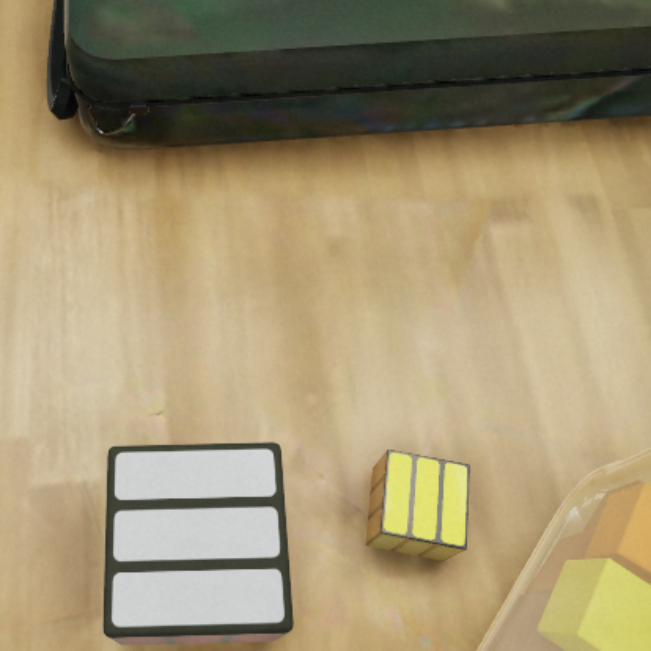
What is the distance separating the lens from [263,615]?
0.25 metres

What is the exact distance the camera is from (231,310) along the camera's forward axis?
34.6 cm

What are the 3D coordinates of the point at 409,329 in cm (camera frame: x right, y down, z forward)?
(3.2, 0.0, 35.4)

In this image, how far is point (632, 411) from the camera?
35.5cm

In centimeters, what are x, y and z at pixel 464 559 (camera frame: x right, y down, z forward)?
(4.7, 8.3, 32.3)

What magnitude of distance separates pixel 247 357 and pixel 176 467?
8.4cm

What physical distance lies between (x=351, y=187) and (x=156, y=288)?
0.328 feet

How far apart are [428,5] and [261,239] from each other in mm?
118

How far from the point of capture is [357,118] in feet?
1.21

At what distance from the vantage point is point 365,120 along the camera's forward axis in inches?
14.57

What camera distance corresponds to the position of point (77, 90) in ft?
1.07

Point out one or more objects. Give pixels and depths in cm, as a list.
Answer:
- puzzle cube (224, 565): 25.4 cm

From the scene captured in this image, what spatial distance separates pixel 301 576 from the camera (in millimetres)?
311

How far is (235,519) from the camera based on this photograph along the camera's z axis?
260 millimetres
